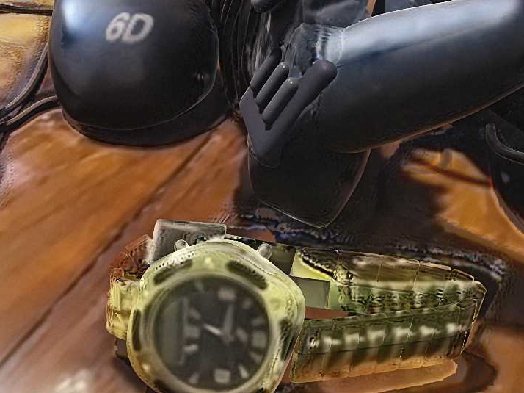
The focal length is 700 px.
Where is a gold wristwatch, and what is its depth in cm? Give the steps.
Location: (197, 327)
Edge pixels: (107, 303), (435, 364)
Size in the image = √((435 - 107)² + (364 - 303)²) = 334 px
Physical size ≈ 8.9 cm
Distance from the camera = focal length · physical size / size in the image = 700 · 8.9 / 334 = 18.7 cm
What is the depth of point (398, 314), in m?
0.176
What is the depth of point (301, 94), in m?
0.199
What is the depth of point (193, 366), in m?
0.173
